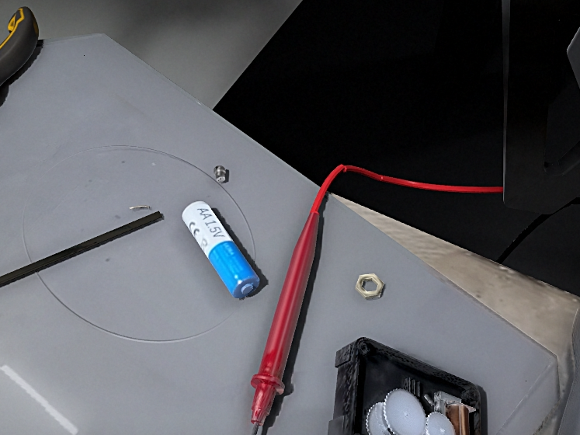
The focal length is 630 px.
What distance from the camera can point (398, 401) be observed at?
0.21 metres

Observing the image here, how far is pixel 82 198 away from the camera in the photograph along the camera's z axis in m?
0.31

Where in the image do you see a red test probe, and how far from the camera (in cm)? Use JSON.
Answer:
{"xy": [271, 357], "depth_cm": 24.2}

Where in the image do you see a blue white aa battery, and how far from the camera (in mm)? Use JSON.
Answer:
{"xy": [224, 262], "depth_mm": 268}

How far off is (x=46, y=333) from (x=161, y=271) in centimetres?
5.6

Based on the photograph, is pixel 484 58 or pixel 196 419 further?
pixel 484 58

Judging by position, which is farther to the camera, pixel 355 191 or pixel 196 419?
pixel 355 191

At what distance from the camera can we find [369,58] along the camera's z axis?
859mm

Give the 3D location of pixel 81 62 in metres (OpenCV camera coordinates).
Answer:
(-0.128, -0.095, 0.375)

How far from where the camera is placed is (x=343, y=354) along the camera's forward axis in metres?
0.22

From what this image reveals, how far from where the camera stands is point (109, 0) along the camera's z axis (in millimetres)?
1378

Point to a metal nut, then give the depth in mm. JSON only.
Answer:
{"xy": [370, 276], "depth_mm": 276}

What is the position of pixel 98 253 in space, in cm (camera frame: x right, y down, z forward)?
(-9.0, 1.7, 28.8)

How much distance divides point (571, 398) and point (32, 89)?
31.6 cm

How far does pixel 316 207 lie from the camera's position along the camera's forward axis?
295 millimetres

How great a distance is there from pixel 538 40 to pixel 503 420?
0.15 m

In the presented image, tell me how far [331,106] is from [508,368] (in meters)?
0.58

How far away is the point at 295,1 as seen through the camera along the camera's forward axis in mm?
1360

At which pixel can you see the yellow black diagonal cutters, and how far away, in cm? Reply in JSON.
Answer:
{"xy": [25, 41], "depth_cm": 36.5}

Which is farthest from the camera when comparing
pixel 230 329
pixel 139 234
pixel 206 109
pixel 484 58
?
pixel 484 58

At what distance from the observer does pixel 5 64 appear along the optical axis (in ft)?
1.16
